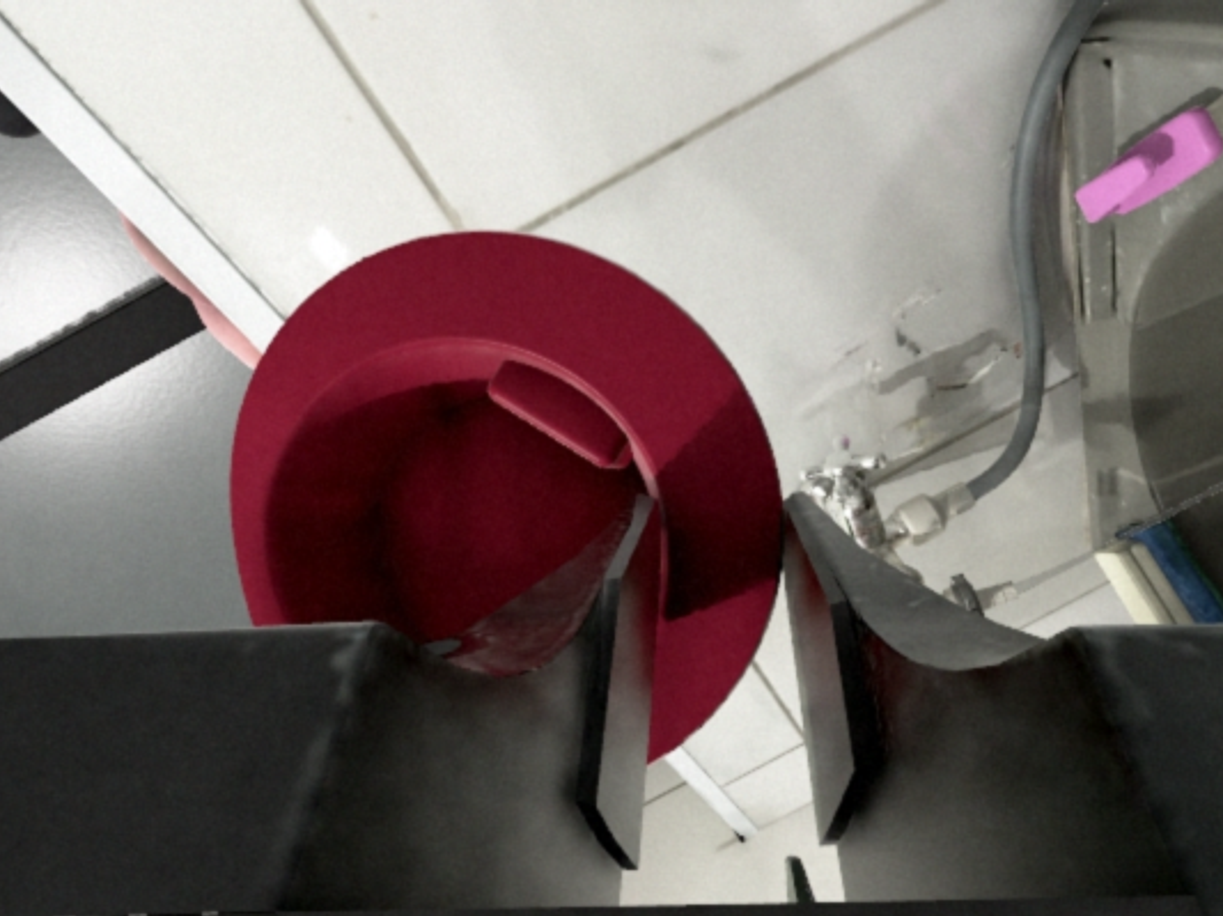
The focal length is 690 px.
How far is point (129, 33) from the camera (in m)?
0.298
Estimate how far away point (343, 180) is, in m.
0.351
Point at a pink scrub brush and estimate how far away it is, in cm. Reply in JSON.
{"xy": [1118, 191], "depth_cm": 37.1}
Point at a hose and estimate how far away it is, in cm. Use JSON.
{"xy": [1026, 246], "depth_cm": 46.5}
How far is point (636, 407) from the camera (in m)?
0.134
